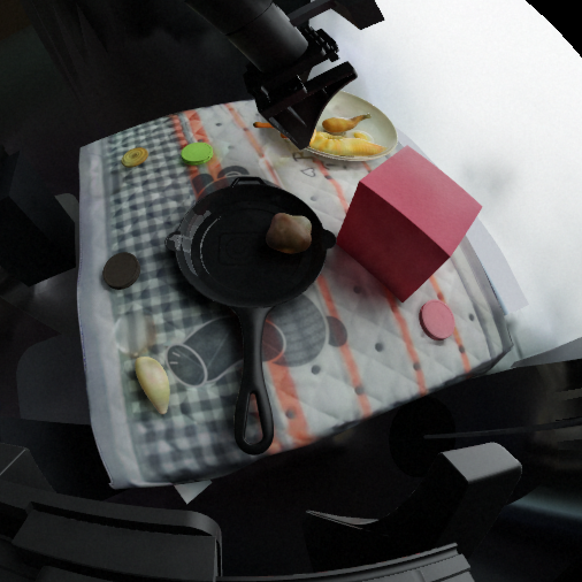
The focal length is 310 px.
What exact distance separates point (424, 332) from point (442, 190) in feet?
0.485

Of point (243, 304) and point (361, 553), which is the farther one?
point (243, 304)

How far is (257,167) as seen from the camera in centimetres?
38.9

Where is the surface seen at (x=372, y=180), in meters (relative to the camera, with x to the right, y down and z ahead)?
(0.075, -0.100, 0.265)

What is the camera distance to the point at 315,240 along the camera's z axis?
336 millimetres

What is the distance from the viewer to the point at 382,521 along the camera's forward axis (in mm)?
66

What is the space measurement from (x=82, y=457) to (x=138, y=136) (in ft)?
1.716

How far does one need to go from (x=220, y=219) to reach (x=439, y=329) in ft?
0.883

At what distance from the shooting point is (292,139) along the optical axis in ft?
1.058

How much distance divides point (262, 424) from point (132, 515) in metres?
0.213

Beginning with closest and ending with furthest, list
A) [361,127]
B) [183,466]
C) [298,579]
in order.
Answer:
[298,579]
[183,466]
[361,127]

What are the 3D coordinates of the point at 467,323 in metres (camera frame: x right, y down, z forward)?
(0.211, 0.029, 0.331)

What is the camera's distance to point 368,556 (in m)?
0.065

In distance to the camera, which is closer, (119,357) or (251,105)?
(119,357)

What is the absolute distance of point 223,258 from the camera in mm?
321

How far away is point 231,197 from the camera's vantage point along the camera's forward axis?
349mm

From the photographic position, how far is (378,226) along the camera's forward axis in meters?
0.283
